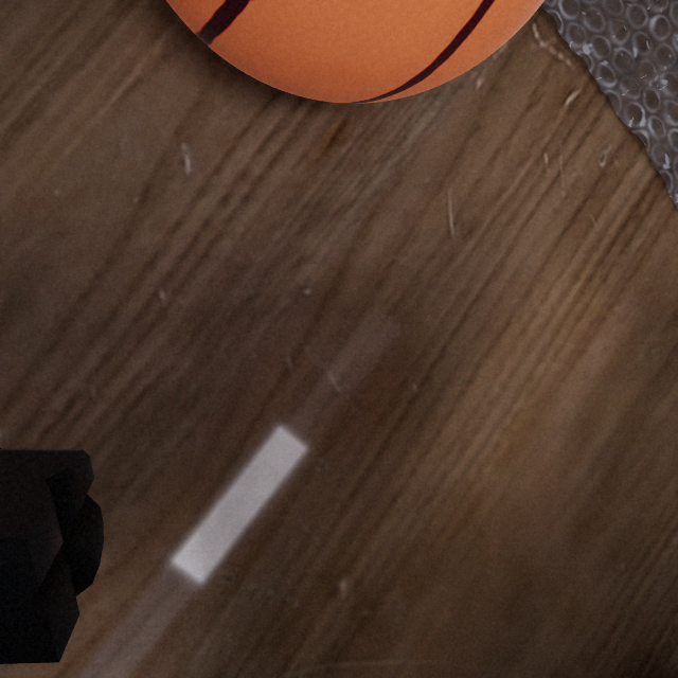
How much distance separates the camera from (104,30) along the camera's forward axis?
20.8 centimetres

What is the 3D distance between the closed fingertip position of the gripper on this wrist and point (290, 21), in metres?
0.104

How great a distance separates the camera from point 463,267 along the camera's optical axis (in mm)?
236

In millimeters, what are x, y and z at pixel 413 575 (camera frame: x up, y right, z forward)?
(-79, 25, 231)

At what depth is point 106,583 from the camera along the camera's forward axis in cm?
20.7

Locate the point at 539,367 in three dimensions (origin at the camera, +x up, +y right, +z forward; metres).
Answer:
(-0.010, 0.070, 0.243)

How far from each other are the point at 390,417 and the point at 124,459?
8.5 cm

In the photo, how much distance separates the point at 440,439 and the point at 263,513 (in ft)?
0.208

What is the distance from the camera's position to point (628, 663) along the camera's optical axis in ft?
0.823

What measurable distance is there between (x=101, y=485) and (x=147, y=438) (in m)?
0.019

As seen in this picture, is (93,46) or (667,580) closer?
(93,46)

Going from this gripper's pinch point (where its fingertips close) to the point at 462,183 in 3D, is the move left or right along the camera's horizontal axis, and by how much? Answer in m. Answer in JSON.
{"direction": "right", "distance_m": 0.033}

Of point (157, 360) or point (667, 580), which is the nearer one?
point (157, 360)

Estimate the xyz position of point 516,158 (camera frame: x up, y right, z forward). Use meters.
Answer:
(0.063, 0.062, 0.241)

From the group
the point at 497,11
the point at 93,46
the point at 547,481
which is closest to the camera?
the point at 497,11

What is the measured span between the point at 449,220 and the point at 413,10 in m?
0.100

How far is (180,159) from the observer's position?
0.213 meters

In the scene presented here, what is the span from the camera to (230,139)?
0.217 m

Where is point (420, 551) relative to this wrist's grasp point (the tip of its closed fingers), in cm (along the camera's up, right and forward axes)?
(-5.3, 1.8, 14.4)

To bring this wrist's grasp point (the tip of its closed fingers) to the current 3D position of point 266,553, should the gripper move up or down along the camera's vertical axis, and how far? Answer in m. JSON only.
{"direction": "down", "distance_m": 0.049}

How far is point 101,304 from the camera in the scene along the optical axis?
207 millimetres

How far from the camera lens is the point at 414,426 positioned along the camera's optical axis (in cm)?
23.1

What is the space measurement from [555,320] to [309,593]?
12.5cm

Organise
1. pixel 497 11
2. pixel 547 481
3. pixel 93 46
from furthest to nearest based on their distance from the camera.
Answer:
1. pixel 547 481
2. pixel 93 46
3. pixel 497 11

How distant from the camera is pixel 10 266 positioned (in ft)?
0.660

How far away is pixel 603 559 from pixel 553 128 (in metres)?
0.155

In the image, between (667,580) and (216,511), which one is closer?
(216,511)
